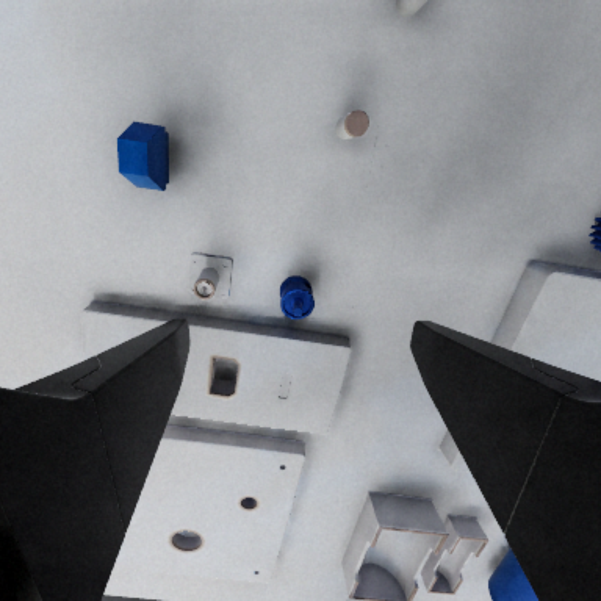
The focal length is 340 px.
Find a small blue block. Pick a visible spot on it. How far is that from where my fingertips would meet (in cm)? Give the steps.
Where the fingertips would meet: pixel (301, 335), depth: about 11.2 cm
Small blue block: pixel (147, 154), depth: about 10.3 cm
Forward = object depth - fingertip depth = 10.3 - 11.2 = -0.9 cm
Right of the fingertips: about -4.7 cm
Down from the fingertips: about -5.6 cm
Distance = sqrt(forward^2 + right^2 + down^2) = sqrt((-0.9)^2 + (-4.7)^2 + (-5.6)^2) = 7.4 cm
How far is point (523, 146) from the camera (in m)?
0.125
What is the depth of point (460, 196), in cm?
13.2
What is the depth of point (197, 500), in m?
0.185
